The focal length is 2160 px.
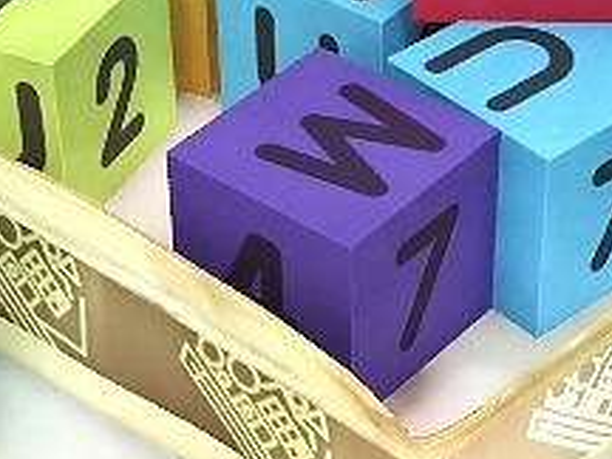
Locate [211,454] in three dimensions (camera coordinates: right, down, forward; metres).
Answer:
(-0.019, 0.046, 0.443)

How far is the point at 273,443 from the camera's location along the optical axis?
0.427m

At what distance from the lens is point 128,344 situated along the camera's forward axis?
0.447 meters

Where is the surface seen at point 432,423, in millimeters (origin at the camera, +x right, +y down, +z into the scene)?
(27, 41, 458)

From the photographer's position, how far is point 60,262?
17.75 inches

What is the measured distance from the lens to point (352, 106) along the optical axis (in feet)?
1.511

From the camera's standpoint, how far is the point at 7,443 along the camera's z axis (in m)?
0.458

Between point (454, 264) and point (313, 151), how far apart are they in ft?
0.133

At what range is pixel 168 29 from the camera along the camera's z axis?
52.1 cm

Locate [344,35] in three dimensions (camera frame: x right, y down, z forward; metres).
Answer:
(0.009, -0.044, 0.497)

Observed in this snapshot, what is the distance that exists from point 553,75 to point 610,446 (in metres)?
0.084

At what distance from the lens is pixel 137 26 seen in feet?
1.662

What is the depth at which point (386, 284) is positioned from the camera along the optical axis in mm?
441

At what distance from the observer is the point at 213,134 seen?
1.488 feet
